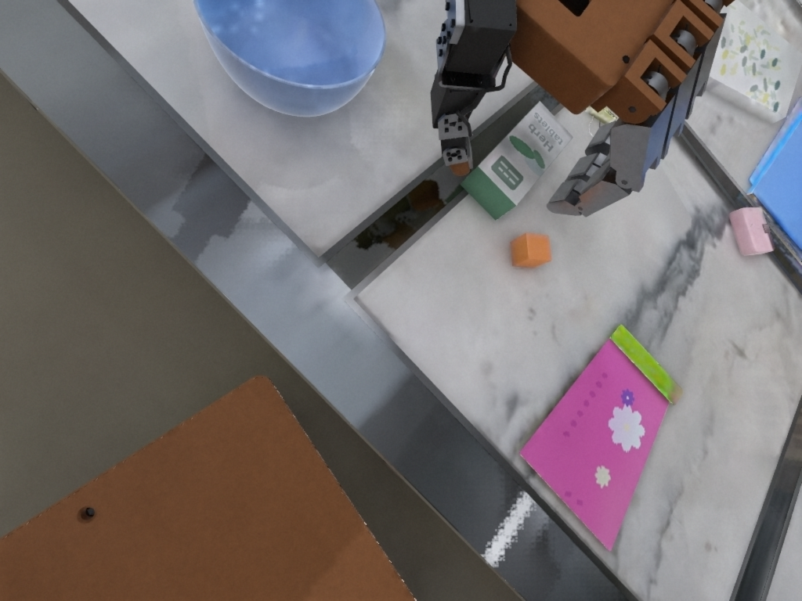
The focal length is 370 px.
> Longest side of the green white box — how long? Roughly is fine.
5 inches, roughly.
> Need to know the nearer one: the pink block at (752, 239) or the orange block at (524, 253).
It looks like the orange block is nearer.
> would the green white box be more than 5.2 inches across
no
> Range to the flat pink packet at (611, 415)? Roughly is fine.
Around 16 inches.
